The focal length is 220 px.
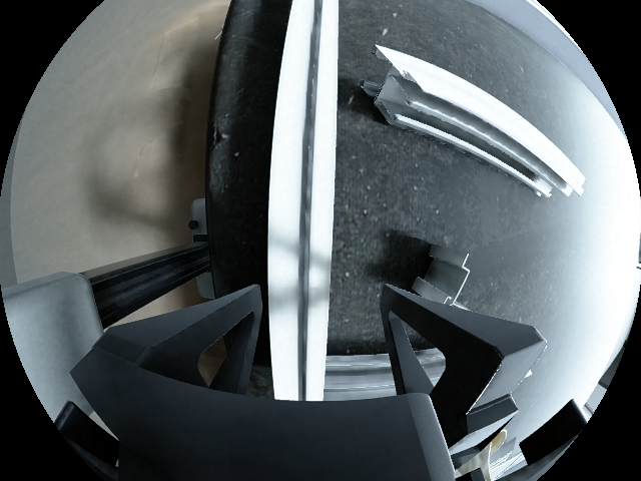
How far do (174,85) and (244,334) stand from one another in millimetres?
1650

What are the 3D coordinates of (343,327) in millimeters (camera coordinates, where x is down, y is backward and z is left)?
(85, -206, -22)

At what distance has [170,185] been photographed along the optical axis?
1.06 m

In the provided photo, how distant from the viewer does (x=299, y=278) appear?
133 mm

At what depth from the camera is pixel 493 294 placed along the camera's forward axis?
0.21 metres

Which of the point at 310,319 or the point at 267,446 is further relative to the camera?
the point at 310,319

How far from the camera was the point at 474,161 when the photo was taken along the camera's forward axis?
7.46 inches

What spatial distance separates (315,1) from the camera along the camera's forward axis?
0.356 ft

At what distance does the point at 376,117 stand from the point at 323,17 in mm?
106

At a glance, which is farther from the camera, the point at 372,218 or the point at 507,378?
the point at 372,218

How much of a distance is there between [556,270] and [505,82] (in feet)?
0.96

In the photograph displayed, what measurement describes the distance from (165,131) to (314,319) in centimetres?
147.7

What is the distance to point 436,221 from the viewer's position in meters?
0.20

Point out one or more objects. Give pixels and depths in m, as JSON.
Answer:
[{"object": "grey corner connector", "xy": [449, 266], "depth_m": 0.170}, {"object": "white frame profile", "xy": [291, 211], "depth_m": 0.128}]

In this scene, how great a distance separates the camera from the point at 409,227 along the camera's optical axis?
19.7cm

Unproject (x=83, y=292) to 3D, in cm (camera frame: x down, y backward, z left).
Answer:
(6.0, -14.7, 27.5)

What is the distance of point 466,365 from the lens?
0.125 ft
